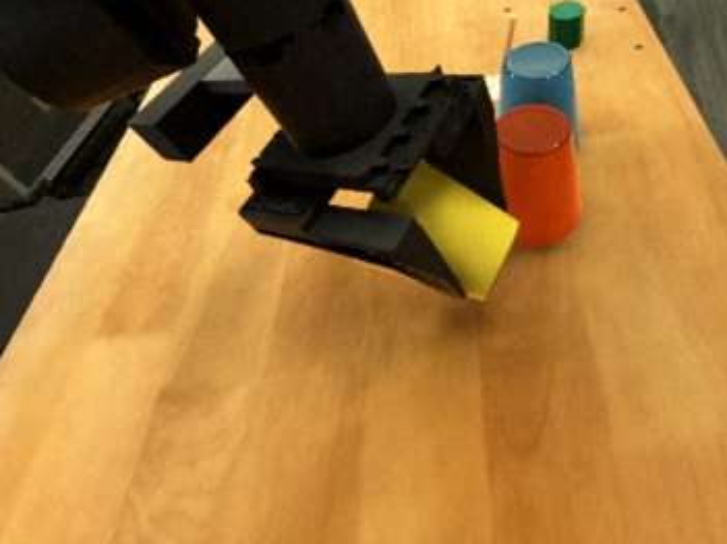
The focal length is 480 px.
- Guess how far the green block seen at (572, 21) is from the lens. I need it in millimetres.
- 450 millimeters
- Tell me which of the point at (52, 414) and the point at (338, 524) is more distant from the lens.
- the point at (52, 414)
- does the point at (388, 501) exceed 600 millimeters in distance from the camera
Return a boolean.
- false
- distance from the point at (52, 414) to the green block seen at (572, 21)? I need it in millimetres.
- 561 millimeters
- I'd like the distance from the camera to the point at (427, 491). I need it in millimetres.
- 280 millimeters
